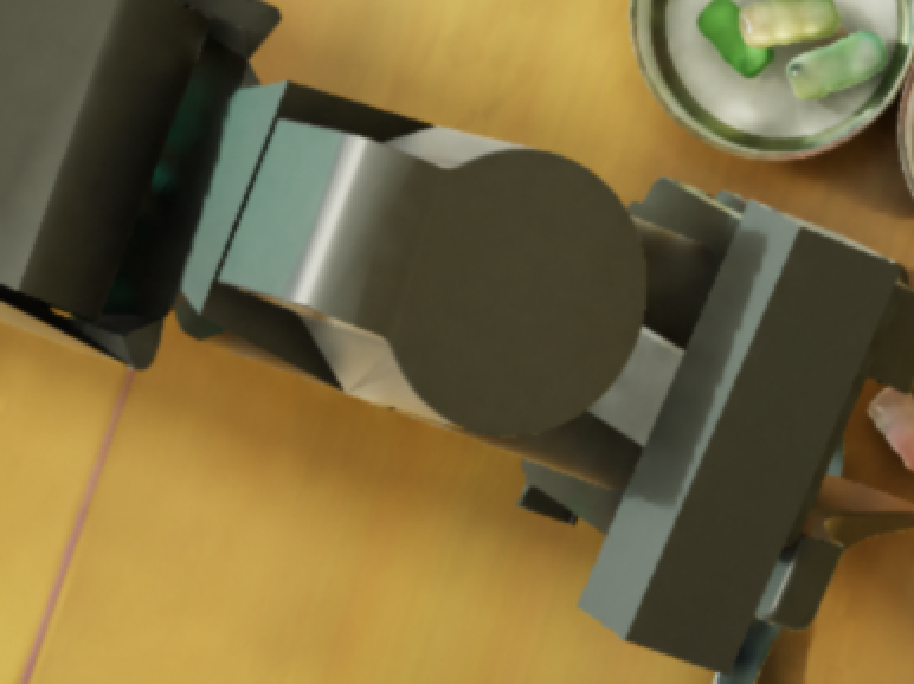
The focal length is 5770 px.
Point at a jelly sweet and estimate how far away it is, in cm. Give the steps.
Pixel: (773, 15)
Edges: (739, 29), (837, 12)
Size in the image = sqrt((837 - 739)^2 + (29 - 12)^2) = 99 px
Actual size: about 2.4 cm
Depth = focal length * actual size / size in the image = 5770 * 2.4 / 99 = 139.9 cm
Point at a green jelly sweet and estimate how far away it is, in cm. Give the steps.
Pixel: (815, 69)
Edges: (790, 84), (885, 46)
Size in the image = sqrt((885 - 790)^2 + (84 - 46)^2) = 102 px
Actual size: about 2.4 cm
Depth = focal length * actual size / size in the image = 5770 * 2.4 / 102 = 135.8 cm
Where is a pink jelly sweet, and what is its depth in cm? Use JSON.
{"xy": [905, 439], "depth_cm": 136.2}
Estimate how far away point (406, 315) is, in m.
1.121
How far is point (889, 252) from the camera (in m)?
1.374
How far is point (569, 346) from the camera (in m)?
1.139
